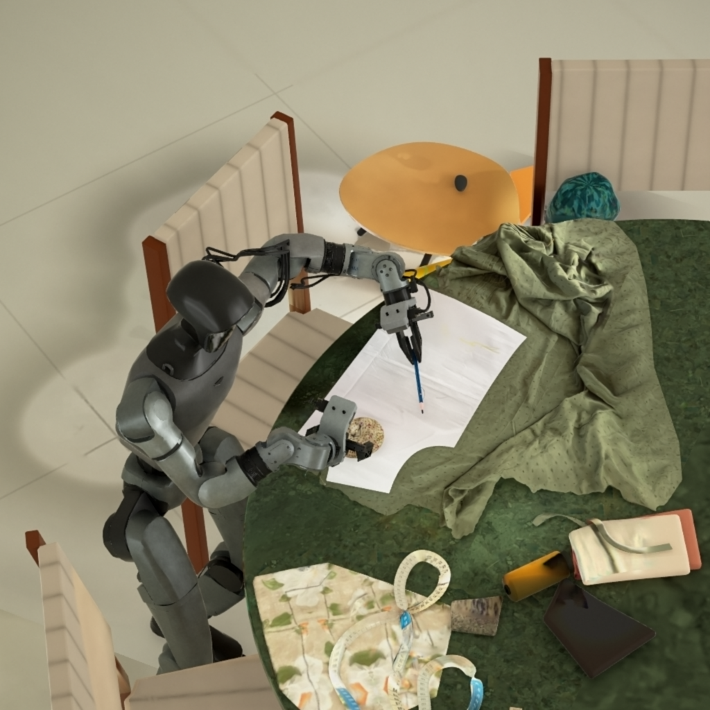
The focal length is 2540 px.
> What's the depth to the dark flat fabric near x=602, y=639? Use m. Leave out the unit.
4.22
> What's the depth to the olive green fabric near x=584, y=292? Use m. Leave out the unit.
4.74
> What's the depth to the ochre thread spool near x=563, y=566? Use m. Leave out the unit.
4.31
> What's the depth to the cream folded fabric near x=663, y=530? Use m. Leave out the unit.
4.36
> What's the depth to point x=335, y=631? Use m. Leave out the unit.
4.27
